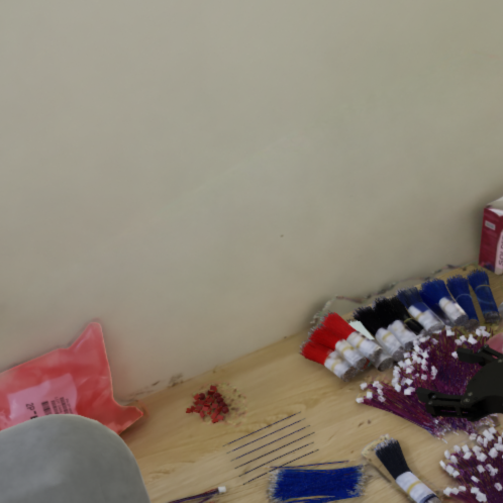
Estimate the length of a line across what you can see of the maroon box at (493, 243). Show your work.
Actual span ~ 10.9 cm
Edges: (489, 270), (500, 210)
Span in the image = sqrt((500 - 489)**2 + (270 - 210)**2) = 61 px
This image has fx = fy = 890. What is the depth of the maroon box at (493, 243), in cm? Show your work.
Distance = focal length * actual span / span in the image = 890 * 10.9 / 61 = 159.0 cm
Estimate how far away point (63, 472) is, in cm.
38.7
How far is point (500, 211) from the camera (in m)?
1.522
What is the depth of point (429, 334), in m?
1.422
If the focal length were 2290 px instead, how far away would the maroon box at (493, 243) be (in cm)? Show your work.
Distance = focal length * actual span / span in the image = 2290 * 10.9 / 61 = 409.2 cm
